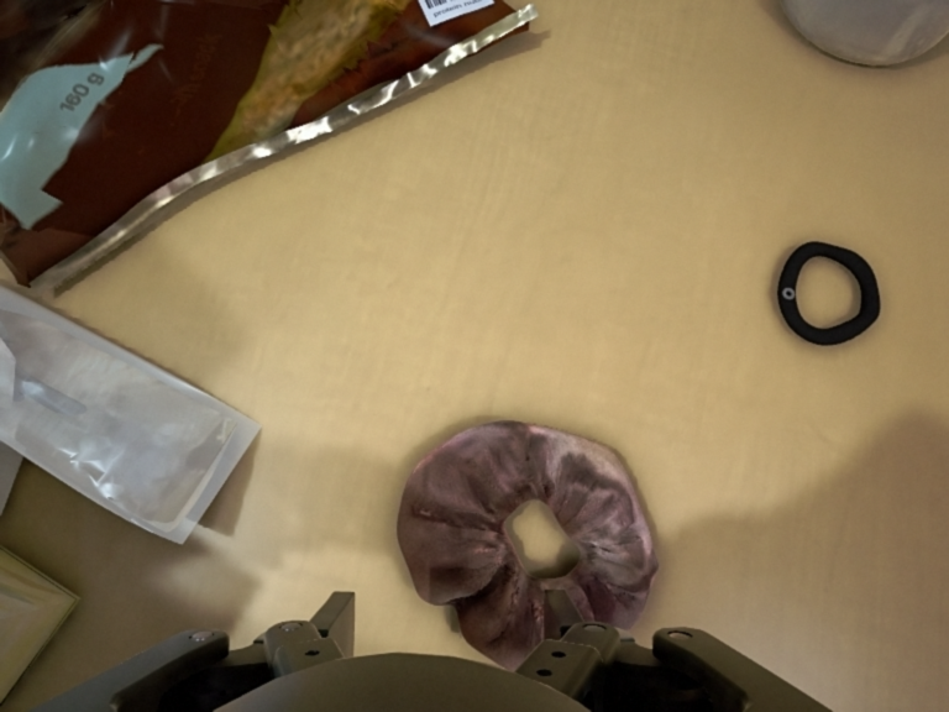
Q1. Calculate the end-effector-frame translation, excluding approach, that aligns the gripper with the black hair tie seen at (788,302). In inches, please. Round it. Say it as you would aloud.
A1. right by six inches, up by five inches

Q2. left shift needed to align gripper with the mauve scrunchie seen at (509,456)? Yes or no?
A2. no

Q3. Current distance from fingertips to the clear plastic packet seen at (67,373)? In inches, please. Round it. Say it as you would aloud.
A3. seven inches

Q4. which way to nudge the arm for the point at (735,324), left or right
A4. right

